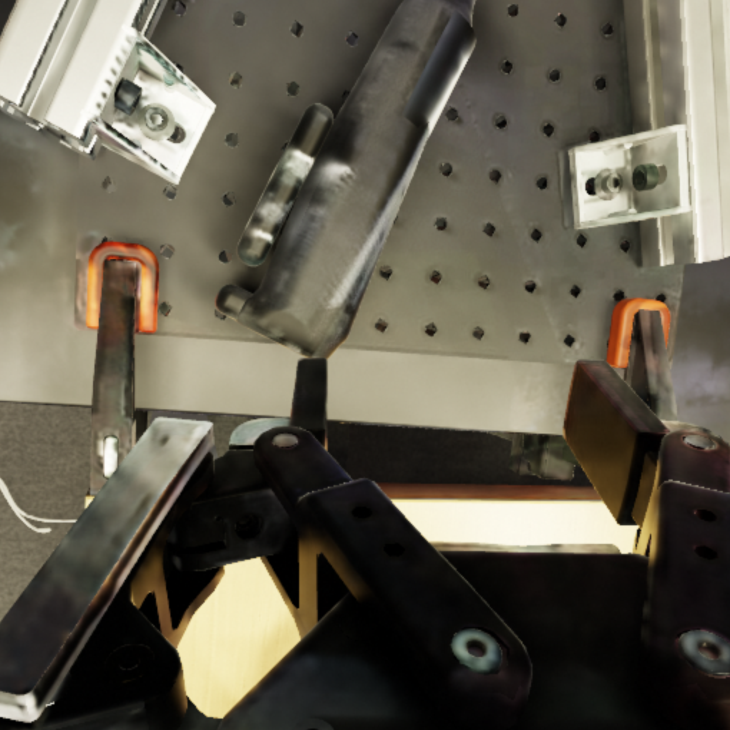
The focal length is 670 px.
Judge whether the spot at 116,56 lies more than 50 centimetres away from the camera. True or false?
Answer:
False
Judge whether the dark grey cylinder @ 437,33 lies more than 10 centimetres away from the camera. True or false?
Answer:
True
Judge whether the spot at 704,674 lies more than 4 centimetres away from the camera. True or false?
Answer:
True
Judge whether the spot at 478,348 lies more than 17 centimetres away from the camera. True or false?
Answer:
True
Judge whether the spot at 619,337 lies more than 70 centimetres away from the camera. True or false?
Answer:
False
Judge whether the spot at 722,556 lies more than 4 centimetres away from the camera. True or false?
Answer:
True
